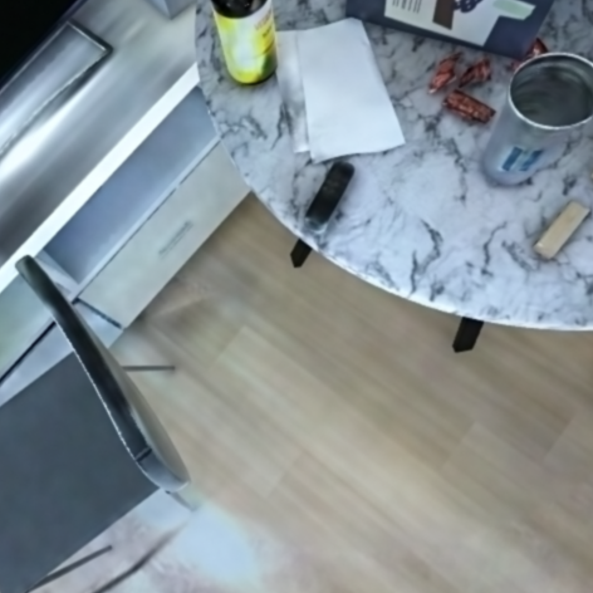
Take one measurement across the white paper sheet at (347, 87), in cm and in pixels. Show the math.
Real size ≈ 11.4 cm
Edge pixels: (305, 95), (383, 81)
Size in the image = √((383 - 305)² + (95 - 81)²) = 79 px
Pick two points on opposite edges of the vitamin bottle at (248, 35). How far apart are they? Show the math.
Real size ≈ 7.5 cm
Edge pixels: (221, 39), (274, 32)
Size in the image = √((274 - 221)² + (39 - 32)²) = 53 px
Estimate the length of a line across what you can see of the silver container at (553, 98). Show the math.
Real size ≈ 9.2 cm
Edge pixels: (507, 84), (561, 143)
Size in the image = √((561 - 507)² + (143 - 84)²) = 80 px
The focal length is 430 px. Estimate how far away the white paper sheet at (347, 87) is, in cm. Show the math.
Distance = focal length · real size / size in the image = 430 · 11.4 / 79 = 62.1 cm
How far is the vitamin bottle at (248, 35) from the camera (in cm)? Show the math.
Distance = focal length · real size / size in the image = 430 · 7.5 / 53 = 60.8 cm
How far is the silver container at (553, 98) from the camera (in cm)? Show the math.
Distance = focal length · real size / size in the image = 430 · 9.2 / 80 = 49.4 cm
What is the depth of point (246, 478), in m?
1.26
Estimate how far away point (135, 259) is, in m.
1.12
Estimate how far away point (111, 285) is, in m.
1.11
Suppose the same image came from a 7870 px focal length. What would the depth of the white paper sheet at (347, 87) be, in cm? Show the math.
Distance = focal length · real size / size in the image = 7870 · 11.4 / 79 = 1135.7 cm
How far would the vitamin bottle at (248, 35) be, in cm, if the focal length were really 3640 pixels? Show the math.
Distance = focal length · real size / size in the image = 3640 · 7.5 / 53 = 515.1 cm
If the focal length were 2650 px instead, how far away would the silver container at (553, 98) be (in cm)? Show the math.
Distance = focal length · real size / size in the image = 2650 · 9.2 / 80 = 304.7 cm
